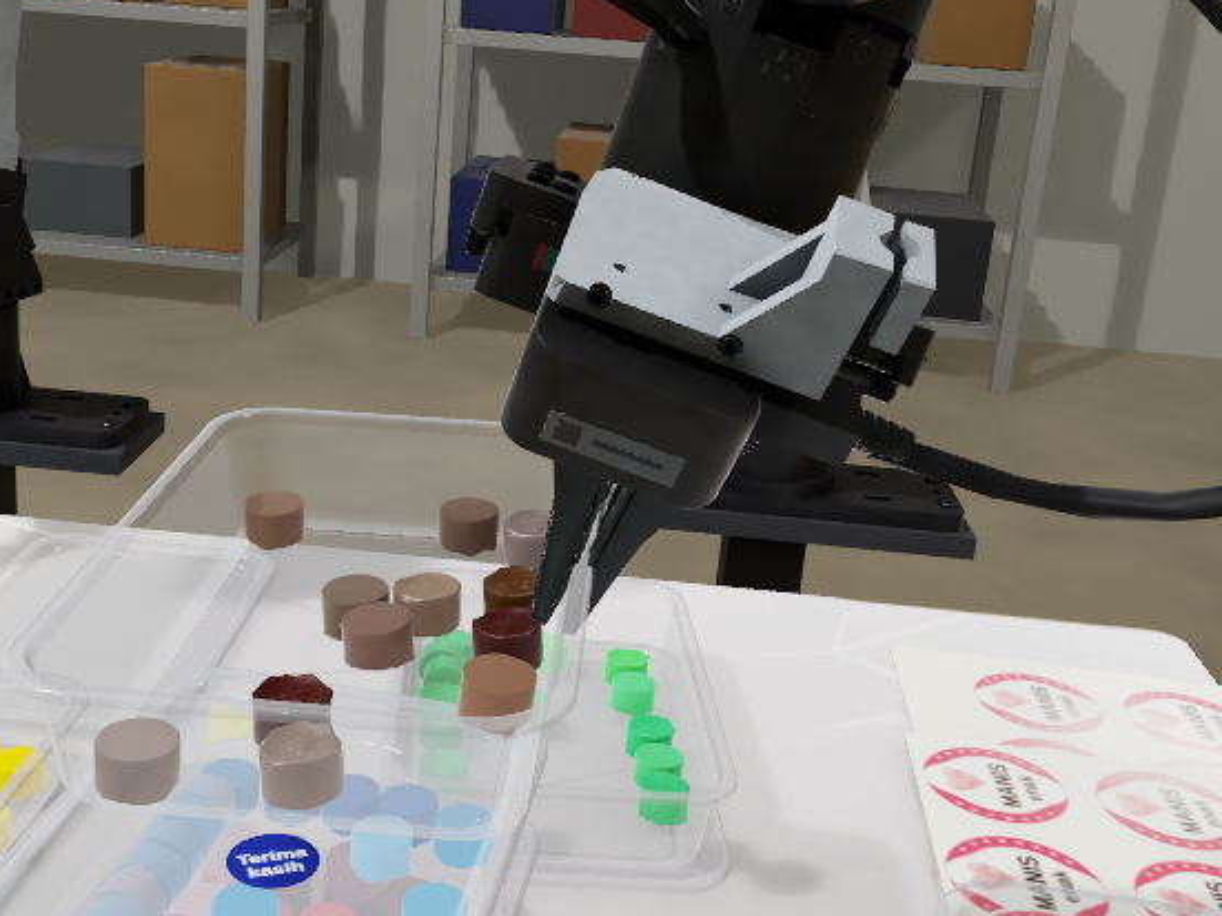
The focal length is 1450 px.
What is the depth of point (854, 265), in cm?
23.5
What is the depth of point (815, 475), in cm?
77.4
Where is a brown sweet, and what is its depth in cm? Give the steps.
Position in the image: (364, 646)
Edge pixels: (343, 639), (412, 633)
Size in the image = sqrt((412 - 343)^2 + (639 - 633)^2) = 69 px
Physical size ≈ 1.7 cm
Depth = focal length * physical size / size in the image = 1450 * 1.7 / 69 = 35.7 cm
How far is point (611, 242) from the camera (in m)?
0.262
